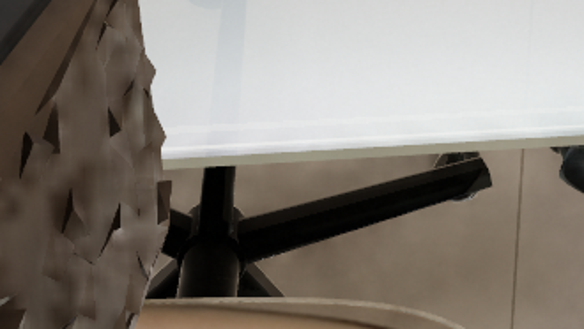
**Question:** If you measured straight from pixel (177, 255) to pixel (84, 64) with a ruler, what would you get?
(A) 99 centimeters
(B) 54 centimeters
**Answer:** A

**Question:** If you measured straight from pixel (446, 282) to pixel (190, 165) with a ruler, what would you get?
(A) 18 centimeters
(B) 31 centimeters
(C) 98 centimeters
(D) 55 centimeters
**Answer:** C

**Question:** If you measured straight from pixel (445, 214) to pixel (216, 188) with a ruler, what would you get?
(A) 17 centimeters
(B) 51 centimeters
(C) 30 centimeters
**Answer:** C

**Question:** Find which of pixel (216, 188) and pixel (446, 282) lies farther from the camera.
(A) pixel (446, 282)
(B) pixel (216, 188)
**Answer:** A

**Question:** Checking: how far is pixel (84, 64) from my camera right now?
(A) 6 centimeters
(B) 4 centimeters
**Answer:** A

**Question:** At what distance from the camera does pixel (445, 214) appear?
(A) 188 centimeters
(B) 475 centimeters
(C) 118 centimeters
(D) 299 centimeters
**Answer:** C

